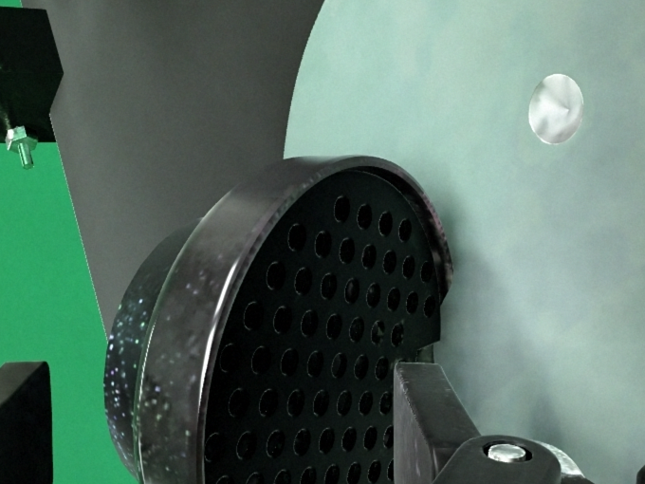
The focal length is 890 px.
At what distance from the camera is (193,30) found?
1.131 feet

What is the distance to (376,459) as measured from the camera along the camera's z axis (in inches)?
7.34

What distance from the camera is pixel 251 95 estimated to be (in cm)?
31.2

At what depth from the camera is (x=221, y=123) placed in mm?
332

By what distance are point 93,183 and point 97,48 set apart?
0.219 feet

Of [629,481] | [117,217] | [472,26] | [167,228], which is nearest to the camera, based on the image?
[629,481]

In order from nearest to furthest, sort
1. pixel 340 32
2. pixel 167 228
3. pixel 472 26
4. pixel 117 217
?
pixel 472 26 → pixel 340 32 → pixel 167 228 → pixel 117 217

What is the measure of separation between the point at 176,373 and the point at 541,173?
84 mm

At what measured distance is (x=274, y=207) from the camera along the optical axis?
14.5cm

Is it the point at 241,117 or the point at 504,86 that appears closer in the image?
the point at 504,86

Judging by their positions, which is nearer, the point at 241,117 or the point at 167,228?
the point at 241,117

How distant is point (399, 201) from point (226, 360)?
1.95 inches

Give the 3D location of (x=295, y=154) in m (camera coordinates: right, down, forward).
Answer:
(-0.008, -0.025, 0.250)

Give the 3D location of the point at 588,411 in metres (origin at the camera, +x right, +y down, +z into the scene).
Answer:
(0.051, 0.032, 0.172)

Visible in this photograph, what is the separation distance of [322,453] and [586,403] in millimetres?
51

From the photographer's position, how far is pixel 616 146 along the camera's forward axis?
0.16m

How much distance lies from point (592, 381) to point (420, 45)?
84 millimetres

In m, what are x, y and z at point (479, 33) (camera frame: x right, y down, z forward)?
(0.033, -0.043, 0.189)

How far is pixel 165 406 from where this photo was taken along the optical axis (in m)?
0.14

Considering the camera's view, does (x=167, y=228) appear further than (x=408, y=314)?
Yes

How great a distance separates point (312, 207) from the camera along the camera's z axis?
15.8 centimetres

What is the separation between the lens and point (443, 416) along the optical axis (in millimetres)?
121

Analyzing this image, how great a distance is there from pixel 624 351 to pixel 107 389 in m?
0.10
